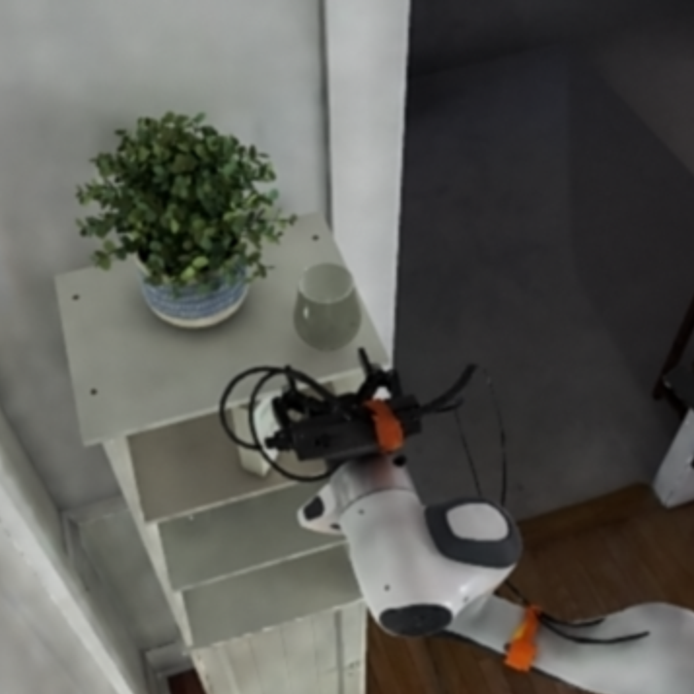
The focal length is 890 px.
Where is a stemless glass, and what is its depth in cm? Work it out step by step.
Location: (325, 315)
Opposite edges: (327, 262), (327, 351)
Apparent size = 351 - 262 = 89 px
True size ≈ 11.3 cm
Distance from the camera = focal length * true size / apparent size = 890 * 11.3 / 89 = 113.0 cm
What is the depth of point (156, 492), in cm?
136.0
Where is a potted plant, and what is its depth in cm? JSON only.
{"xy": [208, 280], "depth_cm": 110.7}
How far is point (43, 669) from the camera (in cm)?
122.4
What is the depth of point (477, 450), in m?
2.937
